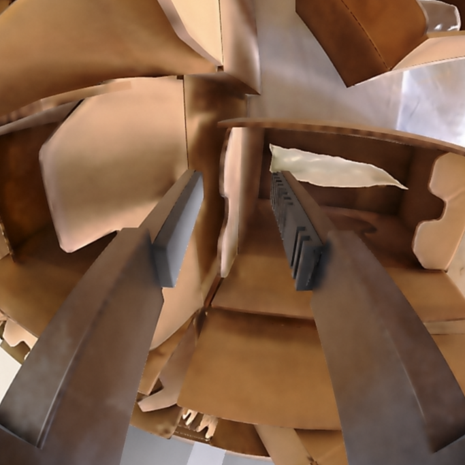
Query: Give the two-axis move, ignoring depth, that centers the gripper on the spot at pixel 0,163. I need it in cm.
Result: 24 to the left and 1 up
Query: Give the two-axis move, ignoring depth, that centers the gripper on the spot at pixel 71,282. I need it in cm.
Result: 13 to the left and 8 down
Query: Give the two-axis move, ignoring depth, that centers the gripper on the spot at pixel 25,281. I need it in cm.
Result: 17 to the left and 8 down
Query: How far ahead of the fingertips, in the direction they point, is the spot at pixel 71,282? I need it in cm.
Result: 2
Query: How far forward is the spot at pixel 0,163, measured from the fingertips along where the gripper points? I need it in cm.
Result: 8
